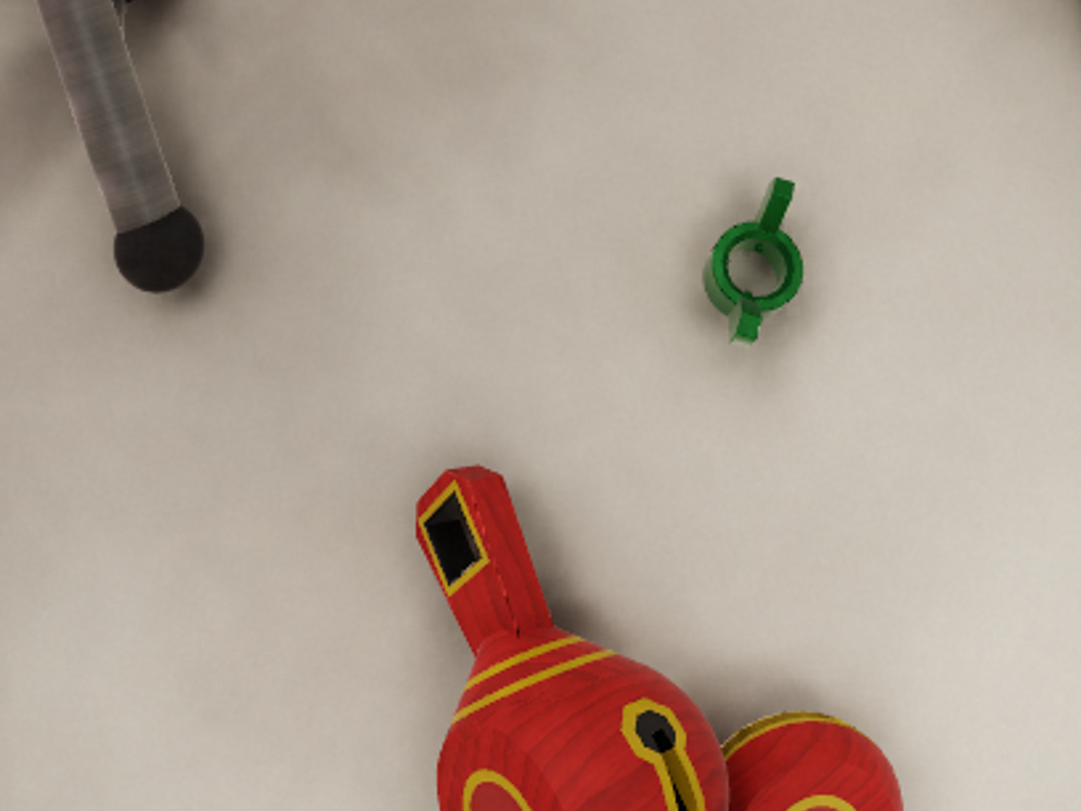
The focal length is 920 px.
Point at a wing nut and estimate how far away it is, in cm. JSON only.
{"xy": [727, 298], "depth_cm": 16.8}
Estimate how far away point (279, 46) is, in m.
0.174
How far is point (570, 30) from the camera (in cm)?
17.6
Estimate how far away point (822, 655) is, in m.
0.181
